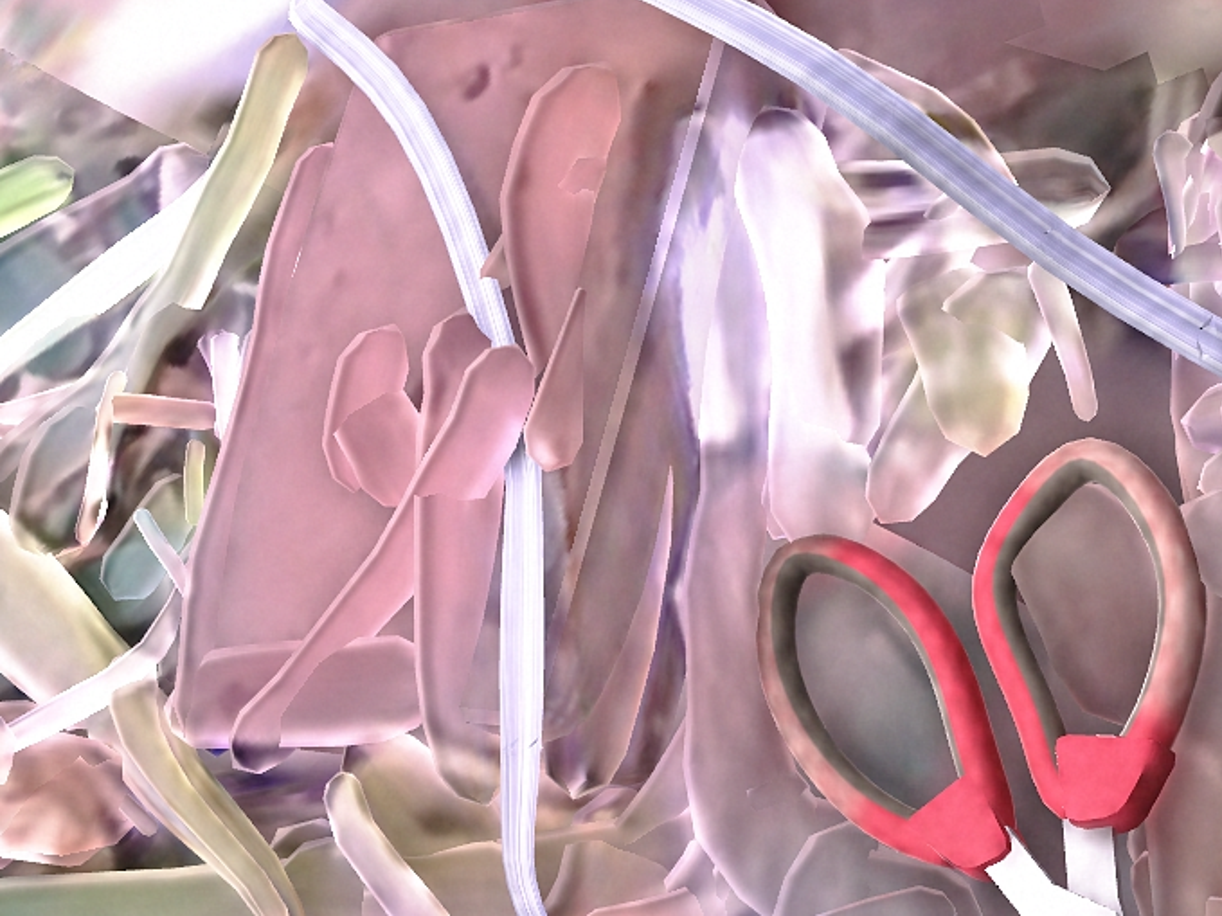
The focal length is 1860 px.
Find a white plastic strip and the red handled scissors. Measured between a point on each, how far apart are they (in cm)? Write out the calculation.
White plastic strip: at (828, 85), depth ≈ 42.2 cm
Red handled scissors: at (972, 830), depth ≈ 36.4 cm
Gap across the image ≈ 15.8 cm
Depth gap = 42.2 - 36.4 = 5.8 cm
Total distance = sqrt(gap across the image^2 + depth gap^2) = sqrt(15.8^2 + 5.8^2) = 16.8 cm
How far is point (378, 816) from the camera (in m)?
0.41
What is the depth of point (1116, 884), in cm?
34.8
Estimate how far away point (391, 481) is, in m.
0.43
